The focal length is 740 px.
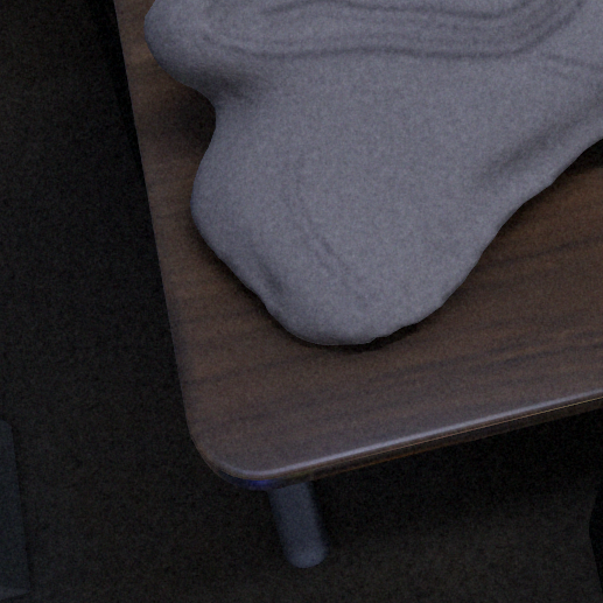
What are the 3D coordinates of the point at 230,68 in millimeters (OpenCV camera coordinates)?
(-27, -89, 286)

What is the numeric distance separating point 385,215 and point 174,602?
0.948 metres

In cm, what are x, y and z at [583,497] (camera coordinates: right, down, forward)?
(43.3, 30.1, 113.0)

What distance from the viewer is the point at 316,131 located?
28.7 centimetres

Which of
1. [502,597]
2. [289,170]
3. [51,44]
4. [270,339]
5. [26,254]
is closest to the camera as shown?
[289,170]

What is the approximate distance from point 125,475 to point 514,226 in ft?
3.128

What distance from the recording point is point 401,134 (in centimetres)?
28.4

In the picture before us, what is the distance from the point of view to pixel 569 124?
286mm

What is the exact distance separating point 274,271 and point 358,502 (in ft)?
2.961

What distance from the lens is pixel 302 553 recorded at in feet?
3.512

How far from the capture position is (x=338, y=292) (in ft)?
0.942

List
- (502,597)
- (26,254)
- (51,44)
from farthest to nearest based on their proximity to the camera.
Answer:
1. (51,44)
2. (26,254)
3. (502,597)

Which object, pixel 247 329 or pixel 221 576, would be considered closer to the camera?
pixel 247 329

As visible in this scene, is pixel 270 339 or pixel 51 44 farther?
pixel 51 44

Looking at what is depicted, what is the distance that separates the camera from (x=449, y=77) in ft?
0.919

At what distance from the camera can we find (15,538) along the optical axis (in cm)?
107.9

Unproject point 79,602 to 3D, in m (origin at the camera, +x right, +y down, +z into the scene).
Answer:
(-0.323, 0.439, 1.081)

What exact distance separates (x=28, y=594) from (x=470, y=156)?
1.047 m

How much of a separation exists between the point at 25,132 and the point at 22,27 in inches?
10.39

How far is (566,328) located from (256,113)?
15.6cm

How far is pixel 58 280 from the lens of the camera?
1.294m

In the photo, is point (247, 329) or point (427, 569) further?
point (427, 569)

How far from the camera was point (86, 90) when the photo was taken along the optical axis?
57.49 inches
